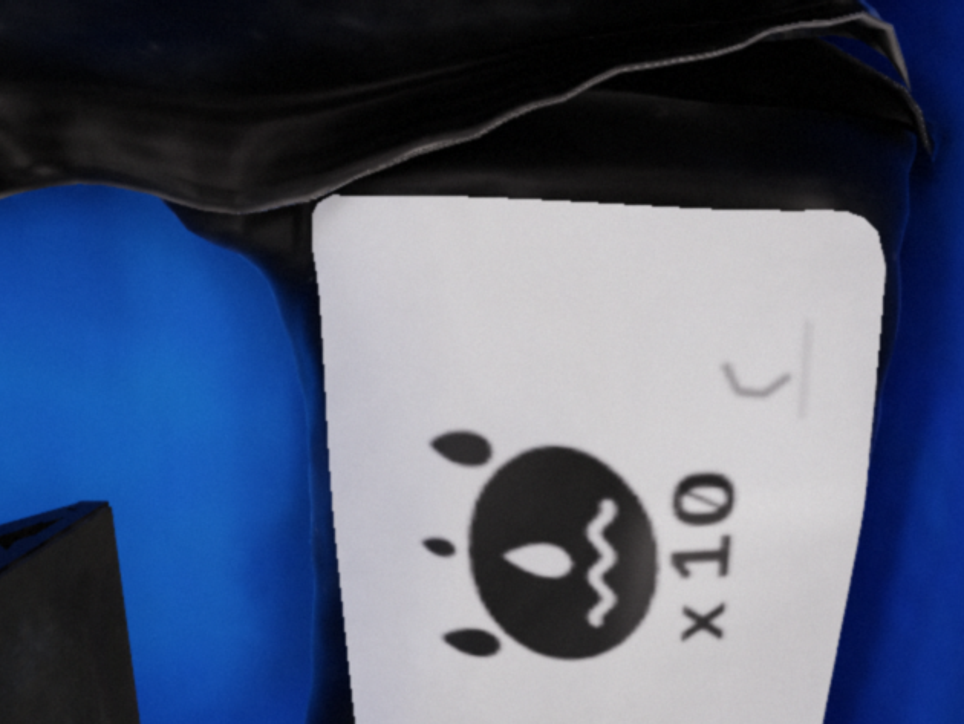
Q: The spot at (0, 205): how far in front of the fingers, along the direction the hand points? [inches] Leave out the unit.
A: 0.6
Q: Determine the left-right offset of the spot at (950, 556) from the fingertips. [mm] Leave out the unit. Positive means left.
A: -44
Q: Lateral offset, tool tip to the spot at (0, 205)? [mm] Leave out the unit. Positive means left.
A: 66
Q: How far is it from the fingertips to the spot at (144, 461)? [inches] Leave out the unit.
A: 2.4
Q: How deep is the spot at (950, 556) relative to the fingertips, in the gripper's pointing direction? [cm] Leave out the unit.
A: 0.6
